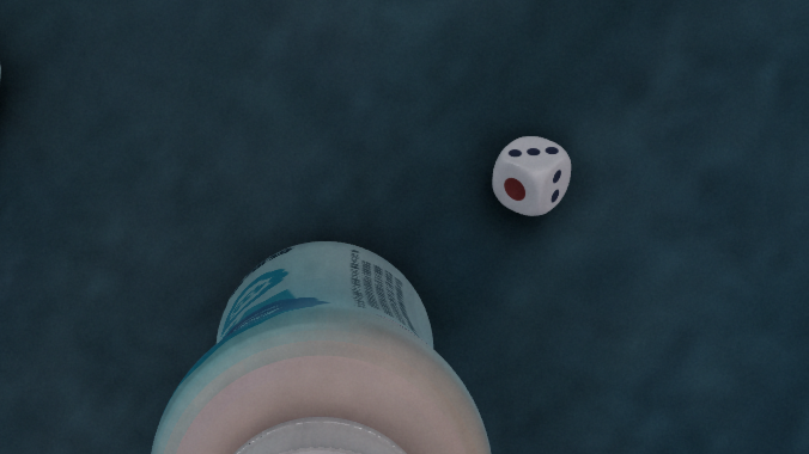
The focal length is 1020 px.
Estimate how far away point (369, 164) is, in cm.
31.8
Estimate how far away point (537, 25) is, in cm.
31.3
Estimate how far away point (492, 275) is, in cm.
32.4
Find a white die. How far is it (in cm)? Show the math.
Position in the image: (541, 173)
Edges: (519, 212), (543, 138)
Apparent size = √((543 - 519)² + (212 - 138)²) = 78 px
Real size ≈ 2.3 cm
Distance = focal length · real size / apparent size = 1020 · 2.3 / 78 = 30.1 cm
